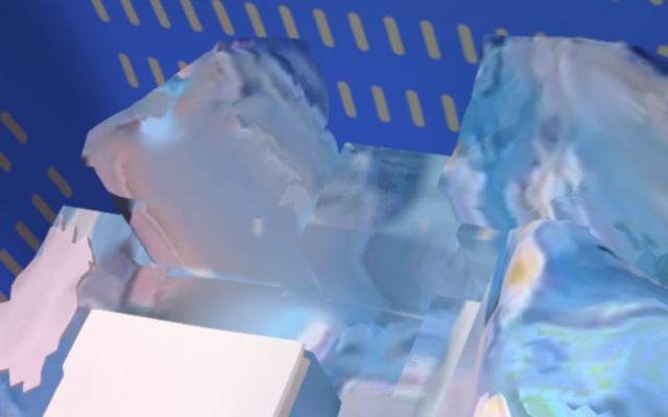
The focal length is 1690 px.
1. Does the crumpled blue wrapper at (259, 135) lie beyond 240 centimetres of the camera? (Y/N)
N
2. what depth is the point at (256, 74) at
99.4 centimetres
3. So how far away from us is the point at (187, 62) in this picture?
106.1 centimetres
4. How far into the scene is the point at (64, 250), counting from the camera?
107.6 centimetres
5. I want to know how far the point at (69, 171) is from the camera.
113.7 centimetres
